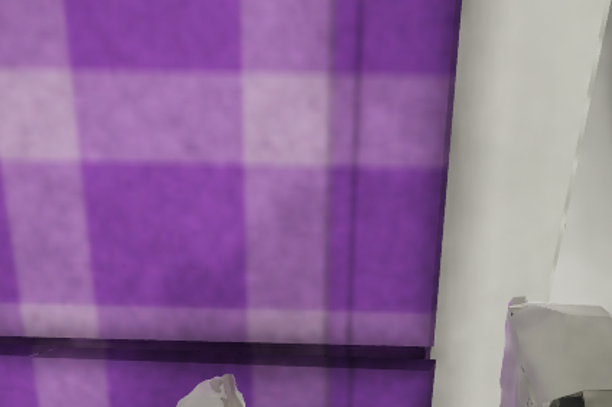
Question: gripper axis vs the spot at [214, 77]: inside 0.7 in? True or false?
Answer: False

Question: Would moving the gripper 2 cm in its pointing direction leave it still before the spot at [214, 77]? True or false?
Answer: True

